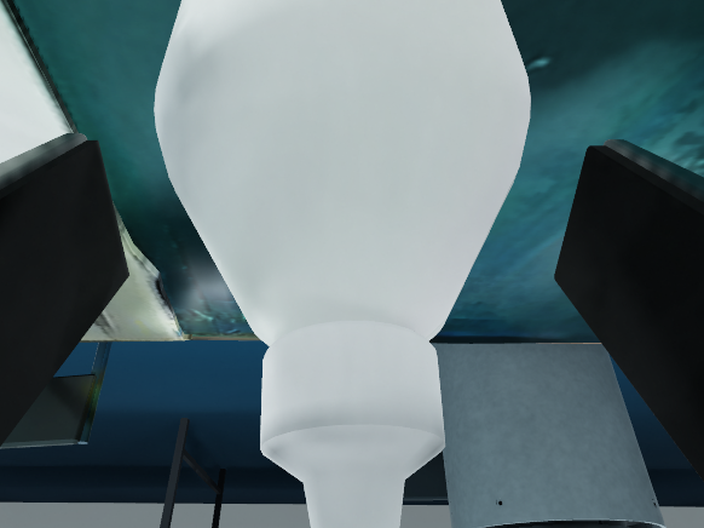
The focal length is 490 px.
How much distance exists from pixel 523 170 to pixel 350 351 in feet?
0.566

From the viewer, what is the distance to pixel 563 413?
0.377 m

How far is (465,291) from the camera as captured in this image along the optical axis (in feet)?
0.946

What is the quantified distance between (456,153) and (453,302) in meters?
0.024

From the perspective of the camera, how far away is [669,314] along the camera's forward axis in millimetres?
67

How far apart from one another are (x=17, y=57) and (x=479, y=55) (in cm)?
16.2

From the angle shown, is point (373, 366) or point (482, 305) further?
point (482, 305)

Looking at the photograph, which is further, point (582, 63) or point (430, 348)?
point (582, 63)

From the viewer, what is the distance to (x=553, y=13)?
0.157m

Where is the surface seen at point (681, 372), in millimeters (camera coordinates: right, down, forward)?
(43, 14, 64)

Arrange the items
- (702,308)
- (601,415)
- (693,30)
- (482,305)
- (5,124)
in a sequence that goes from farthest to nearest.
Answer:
(601,415) > (482,305) > (5,124) > (693,30) > (702,308)

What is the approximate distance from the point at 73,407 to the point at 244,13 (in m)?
0.717

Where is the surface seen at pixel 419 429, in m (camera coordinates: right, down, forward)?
(0.008, 0.021, 0.061)

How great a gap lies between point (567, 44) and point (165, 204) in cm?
17.5

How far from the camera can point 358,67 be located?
0.069m

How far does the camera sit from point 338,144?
0.223ft

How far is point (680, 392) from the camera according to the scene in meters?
0.065

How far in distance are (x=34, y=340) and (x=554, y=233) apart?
230 mm

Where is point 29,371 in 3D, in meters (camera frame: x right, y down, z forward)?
(-0.045, 0.015, 0.068)

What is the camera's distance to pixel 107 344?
2.308 ft

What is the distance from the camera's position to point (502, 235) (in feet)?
0.810

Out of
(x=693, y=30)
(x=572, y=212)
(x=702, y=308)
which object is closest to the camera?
(x=702, y=308)
